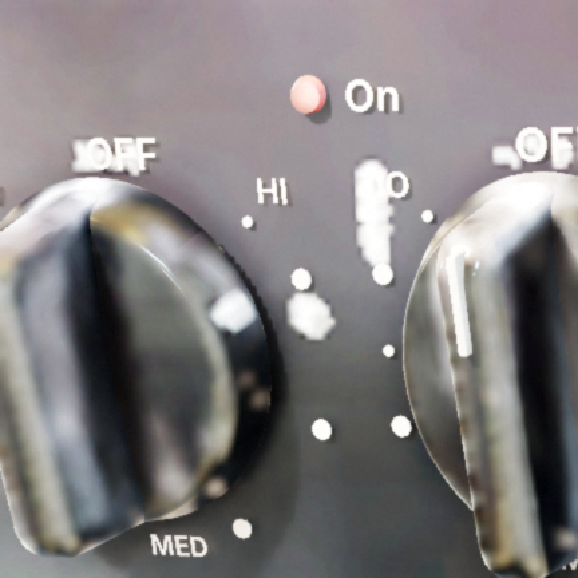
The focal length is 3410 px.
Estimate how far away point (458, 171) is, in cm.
51.6
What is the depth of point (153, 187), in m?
0.538
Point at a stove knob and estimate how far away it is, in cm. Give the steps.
Pixel: (175, 395)
Opposite edges: (135, 186), (135, 525)
Size in pixels = 525 - 186 = 339 px
Actual size ≈ 5.4 cm
Depth = focal length × actual size / size in pixels = 3410 × 5.4 / 339 = 54.3 cm
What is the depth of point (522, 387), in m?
0.494
